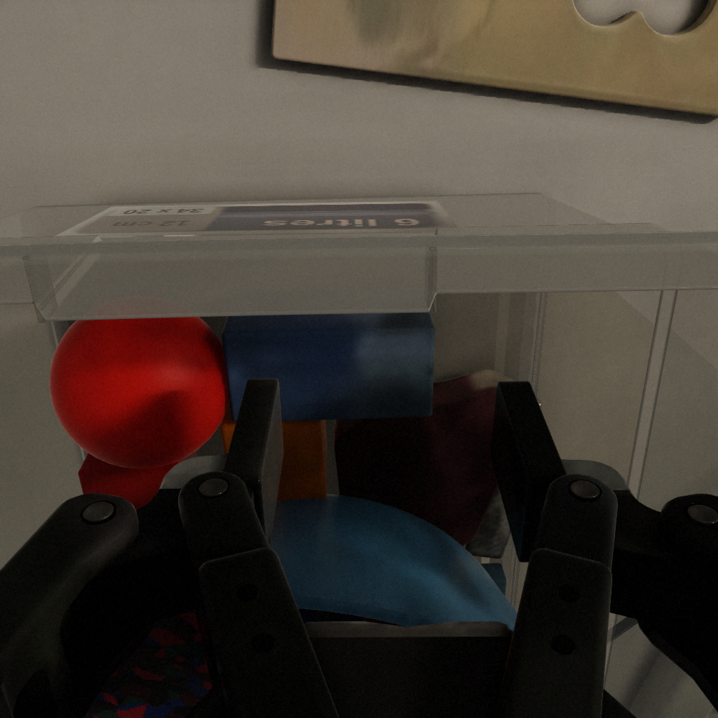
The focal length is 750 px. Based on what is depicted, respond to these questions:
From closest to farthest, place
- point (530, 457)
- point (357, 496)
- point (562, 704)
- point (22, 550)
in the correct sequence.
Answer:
point (562, 704) → point (22, 550) → point (530, 457) → point (357, 496)

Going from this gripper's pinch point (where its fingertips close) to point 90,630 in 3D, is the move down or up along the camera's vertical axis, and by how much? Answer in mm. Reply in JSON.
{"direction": "down", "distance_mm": 35}

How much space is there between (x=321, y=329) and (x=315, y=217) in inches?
1.30

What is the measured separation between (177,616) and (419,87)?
0.15m

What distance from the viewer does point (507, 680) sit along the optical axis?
0.300 feet

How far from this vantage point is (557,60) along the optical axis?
0.644ft

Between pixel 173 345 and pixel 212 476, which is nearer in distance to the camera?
pixel 212 476

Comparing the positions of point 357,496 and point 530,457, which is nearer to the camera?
point 530,457

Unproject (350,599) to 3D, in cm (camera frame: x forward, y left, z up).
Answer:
(16.7, 0.2, -5.4)

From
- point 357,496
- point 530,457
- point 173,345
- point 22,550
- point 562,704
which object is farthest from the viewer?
point 357,496

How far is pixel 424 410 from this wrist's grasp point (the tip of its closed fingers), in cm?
3.6

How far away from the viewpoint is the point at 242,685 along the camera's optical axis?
0.296ft

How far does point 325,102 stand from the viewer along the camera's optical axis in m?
0.20

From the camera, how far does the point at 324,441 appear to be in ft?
0.77

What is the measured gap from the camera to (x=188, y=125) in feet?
0.68

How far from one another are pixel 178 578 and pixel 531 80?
0.501 feet

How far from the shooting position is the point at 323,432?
0.23 metres

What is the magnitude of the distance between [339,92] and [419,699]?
0.16m

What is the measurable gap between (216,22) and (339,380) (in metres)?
0.10

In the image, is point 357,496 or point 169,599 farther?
point 357,496

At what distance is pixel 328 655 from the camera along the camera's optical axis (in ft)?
0.33

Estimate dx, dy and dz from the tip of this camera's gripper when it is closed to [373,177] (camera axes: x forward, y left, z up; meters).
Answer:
(0.036, 0.003, 0.064)

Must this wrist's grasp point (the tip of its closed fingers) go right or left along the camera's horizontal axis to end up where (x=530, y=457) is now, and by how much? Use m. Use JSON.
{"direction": "right", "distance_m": 0.026}

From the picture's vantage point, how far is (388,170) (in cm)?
21.3

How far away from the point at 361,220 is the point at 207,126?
0.06 meters

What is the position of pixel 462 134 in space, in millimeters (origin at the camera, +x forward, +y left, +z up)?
(209, -29, 63)

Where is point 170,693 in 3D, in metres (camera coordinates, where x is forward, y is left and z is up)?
(0.204, 0.052, -0.091)
